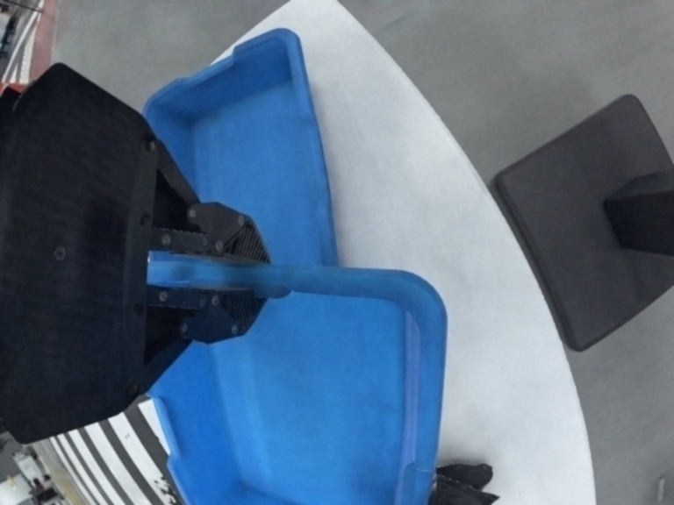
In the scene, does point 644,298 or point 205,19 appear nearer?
point 644,298

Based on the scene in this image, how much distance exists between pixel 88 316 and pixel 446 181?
31.0 cm

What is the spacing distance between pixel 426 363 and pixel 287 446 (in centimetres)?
21.5

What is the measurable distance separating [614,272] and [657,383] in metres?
0.794

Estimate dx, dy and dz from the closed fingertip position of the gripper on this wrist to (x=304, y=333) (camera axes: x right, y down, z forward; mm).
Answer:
(28, 49, 46)

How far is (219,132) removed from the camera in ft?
1.247

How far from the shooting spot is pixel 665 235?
1.235ft

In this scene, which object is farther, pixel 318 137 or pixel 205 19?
pixel 205 19

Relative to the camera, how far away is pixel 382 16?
3.294 feet

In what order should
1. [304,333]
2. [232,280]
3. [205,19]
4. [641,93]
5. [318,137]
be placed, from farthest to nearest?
1. [205,19]
2. [641,93]
3. [318,137]
4. [304,333]
5. [232,280]

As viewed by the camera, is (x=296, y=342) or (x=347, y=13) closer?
(x=296, y=342)

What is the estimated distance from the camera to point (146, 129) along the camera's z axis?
0.069 meters

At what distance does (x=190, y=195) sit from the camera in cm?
11.9

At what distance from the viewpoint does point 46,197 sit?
0.042 m

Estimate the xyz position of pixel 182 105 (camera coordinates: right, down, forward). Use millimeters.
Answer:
(-204, -195, 349)

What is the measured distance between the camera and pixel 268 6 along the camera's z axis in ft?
3.796

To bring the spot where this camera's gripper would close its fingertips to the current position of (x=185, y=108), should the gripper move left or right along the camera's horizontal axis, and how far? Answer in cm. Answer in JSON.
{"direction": "left", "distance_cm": 14.9}

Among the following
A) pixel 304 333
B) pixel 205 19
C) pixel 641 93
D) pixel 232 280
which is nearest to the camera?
pixel 232 280

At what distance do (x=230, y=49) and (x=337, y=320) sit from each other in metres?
0.404

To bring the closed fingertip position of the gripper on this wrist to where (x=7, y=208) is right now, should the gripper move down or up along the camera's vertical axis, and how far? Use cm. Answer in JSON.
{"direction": "up", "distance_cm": 2.4}

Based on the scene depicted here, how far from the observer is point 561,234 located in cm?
66.2

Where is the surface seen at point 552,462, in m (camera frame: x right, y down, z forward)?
(0.280, 0.273, 0.273)

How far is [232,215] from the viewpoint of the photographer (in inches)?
5.70

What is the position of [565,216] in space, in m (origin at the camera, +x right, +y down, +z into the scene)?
(0.589, -0.092, 0.654)

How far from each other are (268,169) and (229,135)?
0.271 feet

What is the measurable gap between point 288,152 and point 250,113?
0.083 m

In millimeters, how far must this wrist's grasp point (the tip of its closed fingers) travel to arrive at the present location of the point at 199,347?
128
